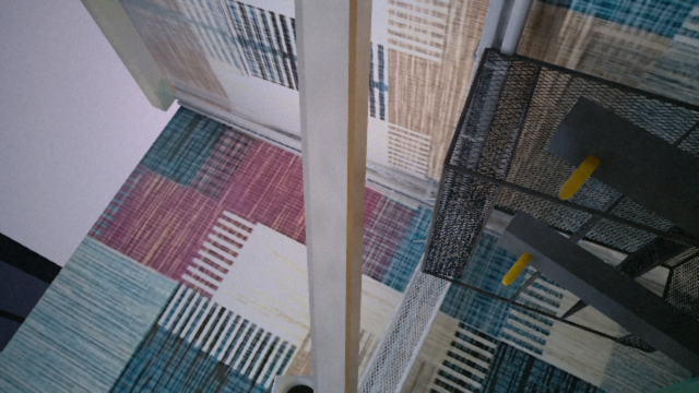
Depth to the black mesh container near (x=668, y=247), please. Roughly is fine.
50 centimetres.
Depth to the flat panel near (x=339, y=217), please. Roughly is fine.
5 centimetres.
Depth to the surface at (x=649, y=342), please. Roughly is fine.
26 centimetres.
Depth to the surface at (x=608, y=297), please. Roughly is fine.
25 centimetres.
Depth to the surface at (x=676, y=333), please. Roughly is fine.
25 centimetres.
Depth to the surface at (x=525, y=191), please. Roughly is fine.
43 centimetres.
